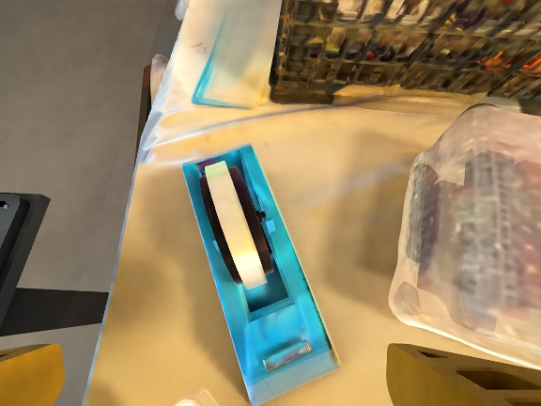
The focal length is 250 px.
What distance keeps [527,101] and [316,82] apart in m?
0.23

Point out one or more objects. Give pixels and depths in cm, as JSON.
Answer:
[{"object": "dark green plastic crate", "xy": [305, 18], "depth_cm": 21.4}]

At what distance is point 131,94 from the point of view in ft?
3.89

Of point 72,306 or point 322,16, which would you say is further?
point 72,306

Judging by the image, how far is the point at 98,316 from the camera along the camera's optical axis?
1.167ft

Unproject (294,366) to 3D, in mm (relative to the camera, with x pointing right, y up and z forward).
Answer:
(15, -99, 150)

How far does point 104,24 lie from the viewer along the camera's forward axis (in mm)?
1363

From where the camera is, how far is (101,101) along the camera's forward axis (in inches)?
46.10

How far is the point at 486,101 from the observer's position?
0.886ft

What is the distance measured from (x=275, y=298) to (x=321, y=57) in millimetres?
229

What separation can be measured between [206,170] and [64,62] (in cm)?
163.8

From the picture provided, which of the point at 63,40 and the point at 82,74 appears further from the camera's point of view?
the point at 63,40

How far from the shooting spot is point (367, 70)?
10.64 inches

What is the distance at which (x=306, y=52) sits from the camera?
246mm

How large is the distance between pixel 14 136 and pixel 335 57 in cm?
146.2

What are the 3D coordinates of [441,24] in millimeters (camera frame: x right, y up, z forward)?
(146, 150, 210)

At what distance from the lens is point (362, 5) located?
204 millimetres

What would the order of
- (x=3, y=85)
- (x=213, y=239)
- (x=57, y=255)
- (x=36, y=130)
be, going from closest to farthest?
1. (x=213, y=239)
2. (x=57, y=255)
3. (x=36, y=130)
4. (x=3, y=85)
